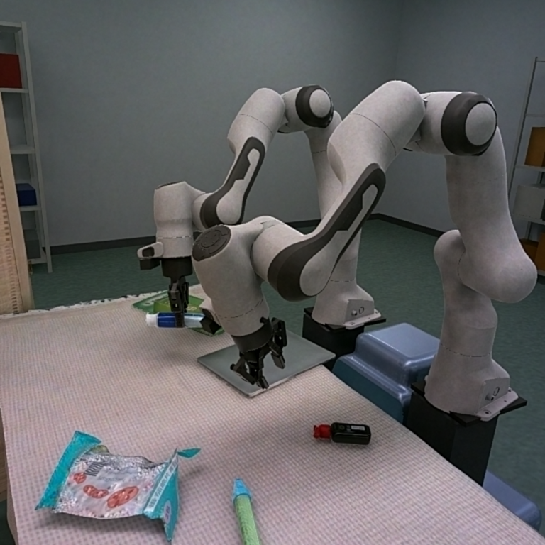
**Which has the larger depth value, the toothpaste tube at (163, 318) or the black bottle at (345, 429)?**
toothpaste tube

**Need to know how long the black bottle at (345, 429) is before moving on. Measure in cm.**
8.1

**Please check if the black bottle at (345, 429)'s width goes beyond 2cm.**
Yes.

